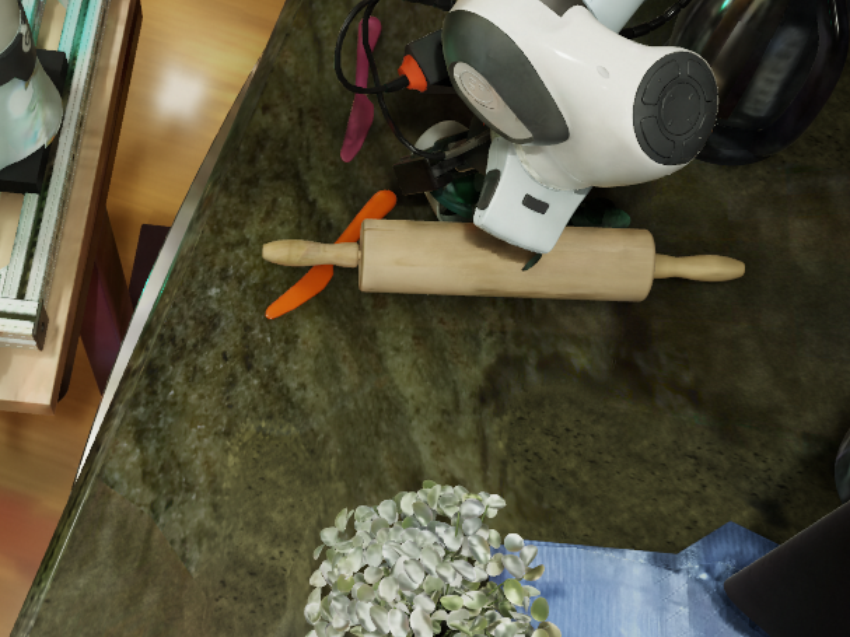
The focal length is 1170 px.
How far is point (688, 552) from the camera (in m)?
0.976
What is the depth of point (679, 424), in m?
1.022
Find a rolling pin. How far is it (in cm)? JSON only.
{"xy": [629, 255], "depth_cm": 100.8}
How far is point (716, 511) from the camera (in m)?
0.994
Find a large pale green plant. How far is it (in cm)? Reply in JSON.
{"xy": [430, 634], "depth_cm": 72.1}
